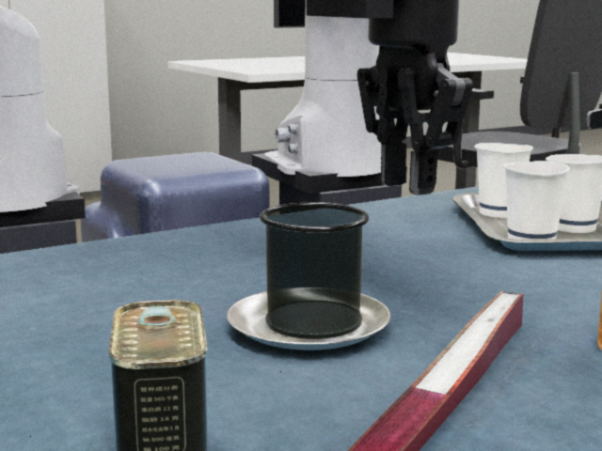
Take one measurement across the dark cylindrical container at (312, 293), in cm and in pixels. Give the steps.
True size ~ 7.9 cm
Edge pixels: (267, 270), (360, 270)
Size in the image = 360 - 267 = 93 px
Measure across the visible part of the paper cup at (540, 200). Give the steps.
True size ~ 6.1 cm
Edge pixels: (507, 200), (562, 200)
Size in the image = 562 - 507 = 55 px
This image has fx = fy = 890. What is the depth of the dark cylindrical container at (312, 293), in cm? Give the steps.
Depth = focal length * true size / size in the image = 890 * 7.9 / 93 = 75.6 cm
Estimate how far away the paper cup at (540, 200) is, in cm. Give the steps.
Depth = focal length * true size / size in the image = 890 * 6.1 / 55 = 98.7 cm
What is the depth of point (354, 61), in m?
1.29
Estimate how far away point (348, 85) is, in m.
1.30
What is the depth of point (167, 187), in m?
1.25
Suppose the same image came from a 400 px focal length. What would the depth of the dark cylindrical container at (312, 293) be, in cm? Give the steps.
Depth = focal length * true size / size in the image = 400 * 7.9 / 93 = 34.0 cm
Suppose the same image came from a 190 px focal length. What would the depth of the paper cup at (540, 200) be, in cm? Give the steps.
Depth = focal length * true size / size in the image = 190 * 6.1 / 55 = 21.1 cm
